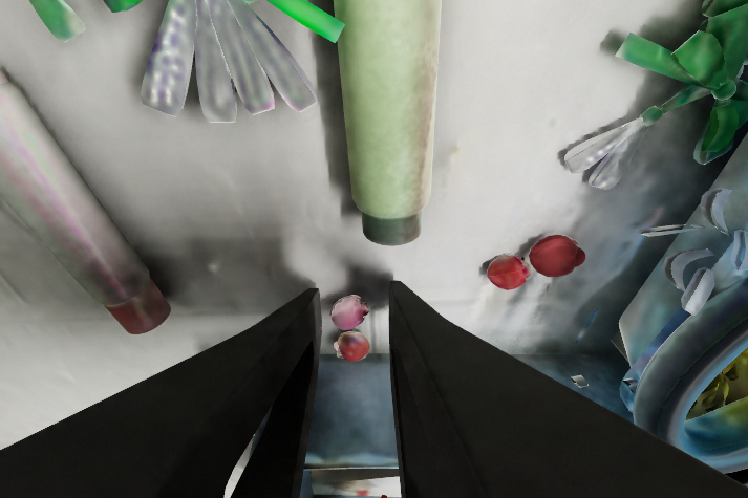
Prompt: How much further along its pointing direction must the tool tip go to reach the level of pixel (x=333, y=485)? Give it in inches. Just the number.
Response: 0.9

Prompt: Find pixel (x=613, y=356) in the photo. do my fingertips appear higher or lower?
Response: higher

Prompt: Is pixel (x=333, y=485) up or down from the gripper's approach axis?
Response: down

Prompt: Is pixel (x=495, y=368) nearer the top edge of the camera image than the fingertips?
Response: no

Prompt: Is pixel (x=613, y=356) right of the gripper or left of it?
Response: right

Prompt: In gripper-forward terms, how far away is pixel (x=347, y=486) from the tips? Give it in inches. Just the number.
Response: 0.9

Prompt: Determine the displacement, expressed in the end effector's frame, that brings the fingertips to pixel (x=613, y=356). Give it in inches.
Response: right by 3.3; down by 1.0; forward by 0.3

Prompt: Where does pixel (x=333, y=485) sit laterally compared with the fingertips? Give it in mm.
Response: left by 15

